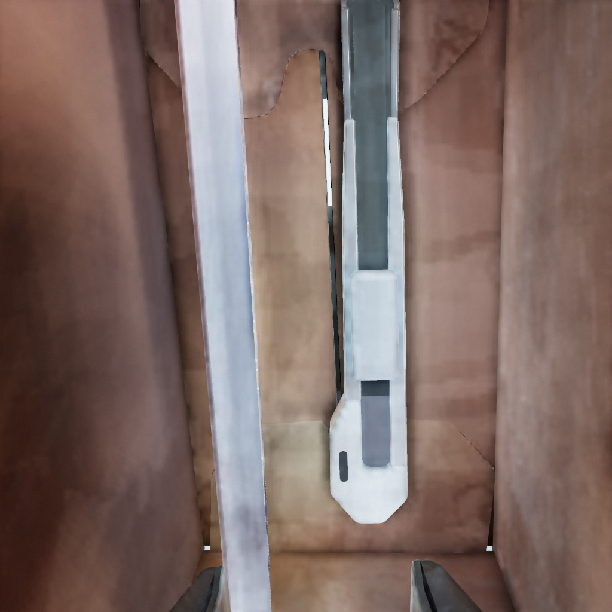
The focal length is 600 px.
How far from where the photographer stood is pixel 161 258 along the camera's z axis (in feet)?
0.607

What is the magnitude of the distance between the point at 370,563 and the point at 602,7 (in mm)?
178

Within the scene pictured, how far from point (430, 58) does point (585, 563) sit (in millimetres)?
134

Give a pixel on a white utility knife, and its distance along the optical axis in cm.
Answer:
(367, 144), 17.1 cm

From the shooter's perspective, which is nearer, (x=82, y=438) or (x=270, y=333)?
(x=82, y=438)

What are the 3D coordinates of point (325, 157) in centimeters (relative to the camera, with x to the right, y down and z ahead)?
(0.6, -4.6, 18.6)

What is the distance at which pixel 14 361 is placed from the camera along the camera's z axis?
4.03 inches

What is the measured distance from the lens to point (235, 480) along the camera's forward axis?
0.127m

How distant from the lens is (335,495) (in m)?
0.198

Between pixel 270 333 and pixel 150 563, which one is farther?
pixel 270 333

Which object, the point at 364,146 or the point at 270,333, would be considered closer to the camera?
the point at 364,146

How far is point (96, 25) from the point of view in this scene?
0.142 m

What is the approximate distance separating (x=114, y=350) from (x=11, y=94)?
63mm

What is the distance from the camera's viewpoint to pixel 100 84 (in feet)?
0.471

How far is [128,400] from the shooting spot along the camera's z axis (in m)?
0.154

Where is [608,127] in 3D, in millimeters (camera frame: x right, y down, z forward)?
(54, -32, 108)

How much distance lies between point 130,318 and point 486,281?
0.354 ft

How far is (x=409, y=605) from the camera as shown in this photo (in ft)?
0.621
